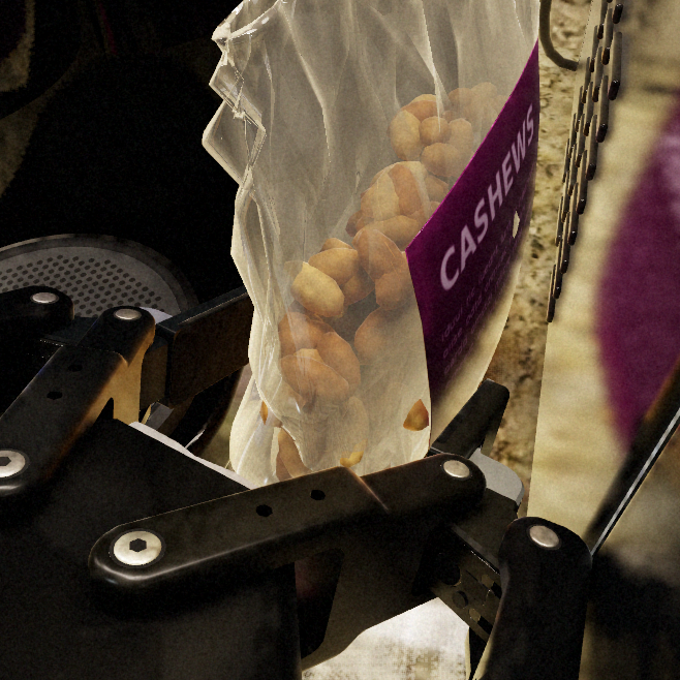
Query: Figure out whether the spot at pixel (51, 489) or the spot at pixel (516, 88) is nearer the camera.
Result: the spot at pixel (51, 489)
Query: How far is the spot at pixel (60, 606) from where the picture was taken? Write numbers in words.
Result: eighty-six millimetres
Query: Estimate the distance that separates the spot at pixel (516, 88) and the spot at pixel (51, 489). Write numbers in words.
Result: one hundred forty-nine millimetres
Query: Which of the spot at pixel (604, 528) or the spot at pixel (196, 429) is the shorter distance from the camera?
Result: the spot at pixel (604, 528)
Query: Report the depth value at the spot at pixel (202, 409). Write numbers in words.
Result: two hundred thirty-eight millimetres
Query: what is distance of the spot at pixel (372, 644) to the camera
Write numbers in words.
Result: two hundred sixteen millimetres
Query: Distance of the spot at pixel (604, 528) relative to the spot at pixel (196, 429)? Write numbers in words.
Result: one hundred fifty-five millimetres
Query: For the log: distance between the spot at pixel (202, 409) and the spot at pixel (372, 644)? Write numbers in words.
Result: ninety-five millimetres
